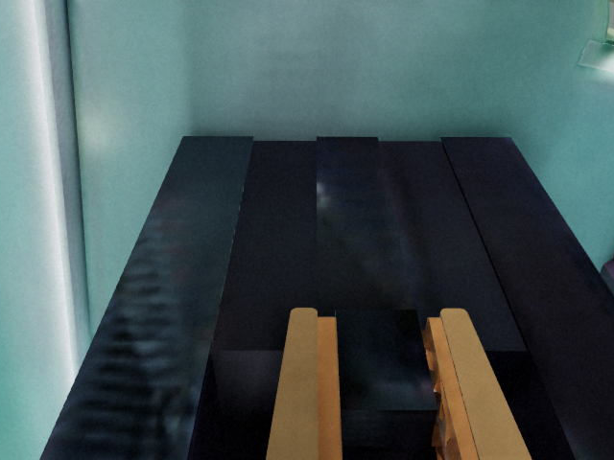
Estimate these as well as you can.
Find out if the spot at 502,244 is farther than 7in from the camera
no
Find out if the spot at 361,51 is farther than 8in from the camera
no
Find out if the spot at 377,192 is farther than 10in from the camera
no
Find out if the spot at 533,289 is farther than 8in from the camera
no
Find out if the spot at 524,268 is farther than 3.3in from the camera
yes
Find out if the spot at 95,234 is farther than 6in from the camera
yes
